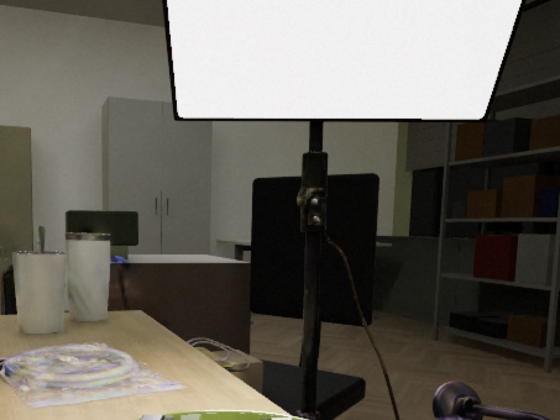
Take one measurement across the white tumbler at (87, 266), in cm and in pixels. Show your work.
Physical span ≈ 15.5 cm
Edge pixels: (87, 235), (87, 322)
Span in the image = 322 - 235 = 87 px
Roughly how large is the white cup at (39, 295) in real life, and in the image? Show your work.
Physical span ≈ 12.8 cm
Edge pixels: (39, 253), (39, 334)
Span in the image = 334 - 253 = 81 px
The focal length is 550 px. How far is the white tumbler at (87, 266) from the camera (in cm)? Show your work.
Depth = focal length · physical span / span in the image = 550 · 15.5 / 87 = 98.0 cm
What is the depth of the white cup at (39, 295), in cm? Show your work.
Depth = focal length · physical span / span in the image = 550 · 12.8 / 81 = 86.9 cm
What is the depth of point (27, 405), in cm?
53.4
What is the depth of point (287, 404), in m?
1.391
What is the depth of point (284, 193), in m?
1.777
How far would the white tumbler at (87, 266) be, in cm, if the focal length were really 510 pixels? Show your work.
Depth = focal length · physical span / span in the image = 510 · 15.5 / 87 = 90.9 cm
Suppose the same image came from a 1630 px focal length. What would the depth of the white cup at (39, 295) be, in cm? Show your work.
Depth = focal length · physical span / span in the image = 1630 · 12.8 / 81 = 257.6 cm
